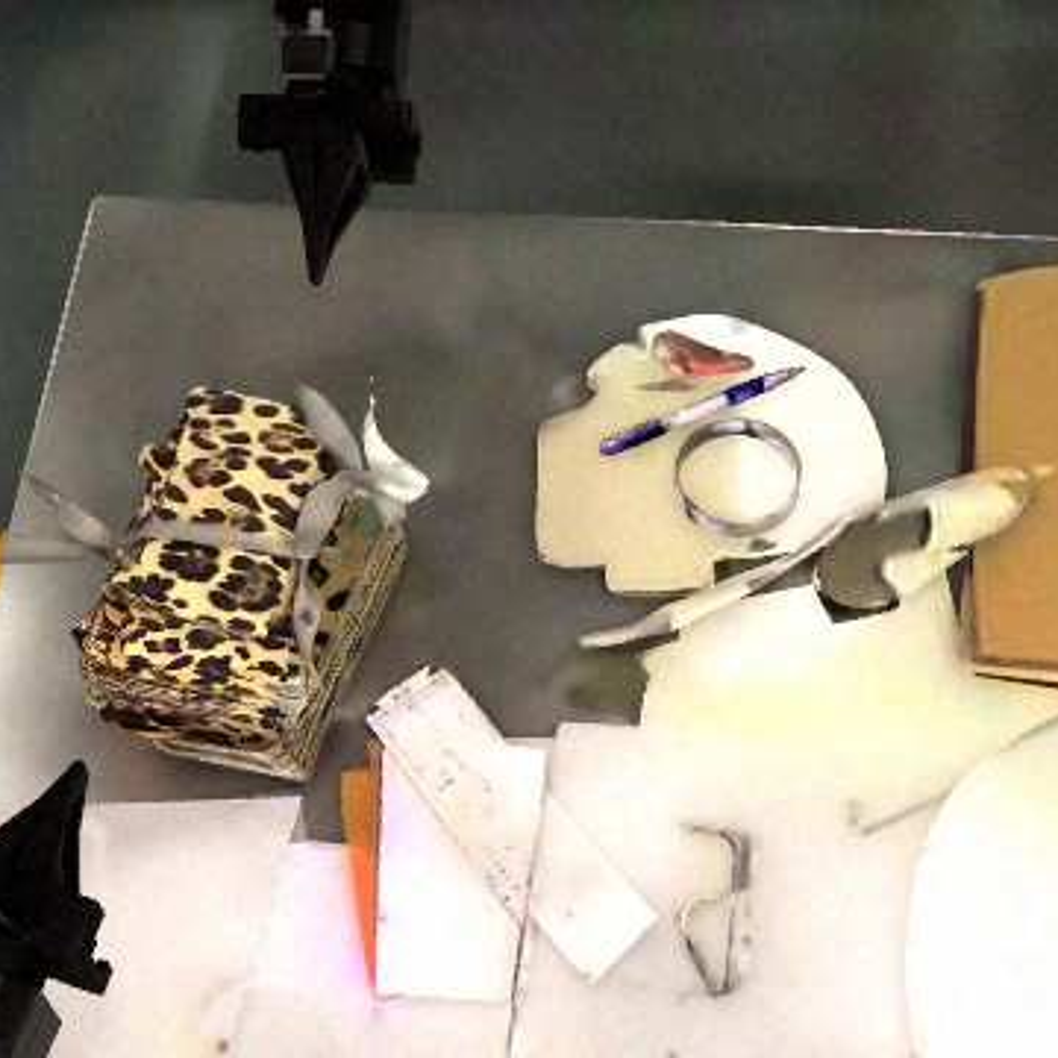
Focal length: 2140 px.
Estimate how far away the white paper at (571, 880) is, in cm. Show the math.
Real size ≈ 5.6 cm
Endpoints: (532, 915), (600, 855)
Apparent size = √((600 - 532)² + (915 - 855)²) = 91 px
Distance from the camera = focal length · real size / apparent size = 2140 · 5.6 / 91 = 131.7 cm
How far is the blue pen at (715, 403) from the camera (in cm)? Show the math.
Real size ≈ 15.2 cm
Endpoints: (599, 450), (805, 368)
Apparent size = √((805 - 599)² + (450 - 368)²) = 222 px
Distance from the camera = focal length · real size / apparent size = 2140 · 15.2 / 222 = 146.5 cm
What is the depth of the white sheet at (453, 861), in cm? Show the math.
Real size ≈ 16.4 cm
Endpoints: (444, 998), (461, 743)
Apparent size = √((461 - 444)² + (998 - 743)²) = 256 px
Distance from the camera = focal length · real size / apparent size = 2140 · 16.4 / 256 = 137.1 cm
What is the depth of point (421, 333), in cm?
151.9
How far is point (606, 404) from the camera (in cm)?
145.6
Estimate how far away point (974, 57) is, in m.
2.52
